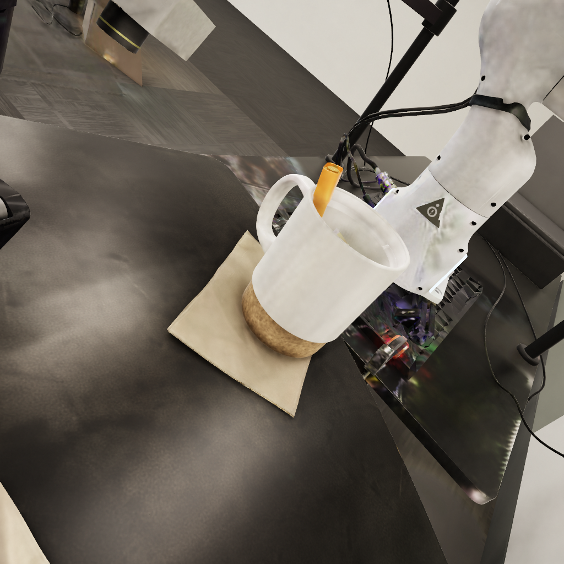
Under 15 centimeters from the camera, the white mug near (310, 278)? Write 1 for yes and 0 for no.
=> 0
Given the point at (492, 32) and the point at (542, 558), return the one farther from the camera.
=> point at (542, 558)
delta depth the point at (492, 341) vs the point at (428, 272), in centimeters?
=> 14.6
I need to know which of the point at (34, 224) and the point at (157, 153) is farther from the camera.
=> point at (157, 153)
From this vantage point, how far off is the point at (463, 213), in centimeters?
=> 58.9
